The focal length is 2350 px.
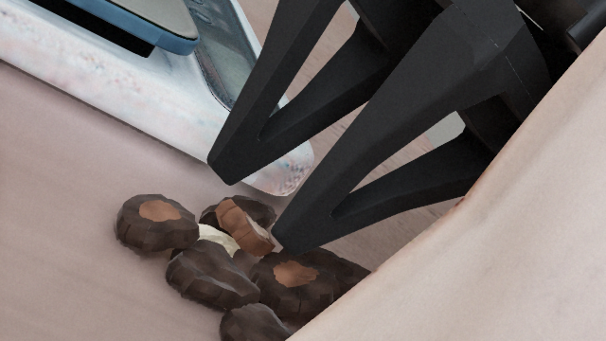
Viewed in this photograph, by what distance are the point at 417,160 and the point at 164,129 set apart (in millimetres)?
89

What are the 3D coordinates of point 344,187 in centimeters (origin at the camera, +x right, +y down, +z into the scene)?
(1.1, 0.4, 62.0)

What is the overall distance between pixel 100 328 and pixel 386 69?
0.14 meters

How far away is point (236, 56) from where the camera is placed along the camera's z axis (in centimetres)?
75.7

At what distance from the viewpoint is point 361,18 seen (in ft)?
2.17

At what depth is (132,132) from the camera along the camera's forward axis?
0.69 m

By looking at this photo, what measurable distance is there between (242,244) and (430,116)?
0.219ft

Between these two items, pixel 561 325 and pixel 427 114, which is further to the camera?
pixel 427 114

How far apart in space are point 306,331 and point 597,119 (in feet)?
0.30

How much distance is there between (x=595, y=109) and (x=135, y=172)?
17.2cm

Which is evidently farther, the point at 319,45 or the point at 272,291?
the point at 319,45

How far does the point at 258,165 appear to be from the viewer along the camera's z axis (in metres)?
0.65

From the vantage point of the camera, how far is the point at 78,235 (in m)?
0.60

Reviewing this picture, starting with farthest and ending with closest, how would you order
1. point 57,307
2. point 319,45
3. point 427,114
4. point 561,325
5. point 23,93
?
point 319,45 > point 23,93 > point 427,114 > point 57,307 > point 561,325

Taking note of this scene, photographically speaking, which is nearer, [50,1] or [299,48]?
[299,48]

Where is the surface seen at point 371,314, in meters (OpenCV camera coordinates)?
(0.016, 0.034, 0.562)

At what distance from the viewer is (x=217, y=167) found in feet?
2.11

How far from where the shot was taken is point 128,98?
0.69 metres

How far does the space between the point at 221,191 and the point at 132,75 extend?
0.143 feet

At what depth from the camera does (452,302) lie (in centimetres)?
53.8

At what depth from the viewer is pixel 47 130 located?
65.0 cm

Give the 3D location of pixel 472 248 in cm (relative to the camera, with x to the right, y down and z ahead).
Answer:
(4.0, 1.8, 54.8)

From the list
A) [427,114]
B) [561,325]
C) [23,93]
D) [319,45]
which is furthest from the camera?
[319,45]
